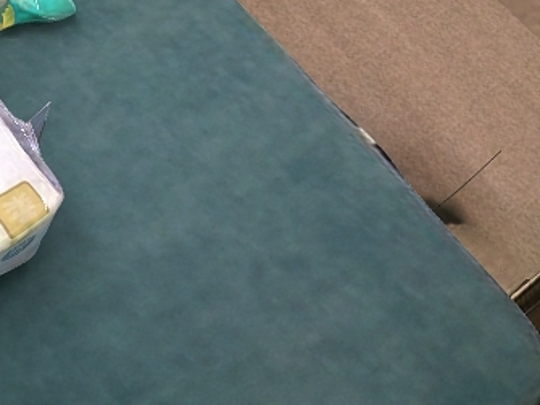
**distance from camera to pixel (x=108, y=37)?**
Its depth is about 837 mm.

**how far is it pixel (x=253, y=334) to pixel (x=49, y=92)**
Around 240 mm.

**how far pixel (x=308, y=179) from pixel (x=108, y=37)**
About 195 mm.

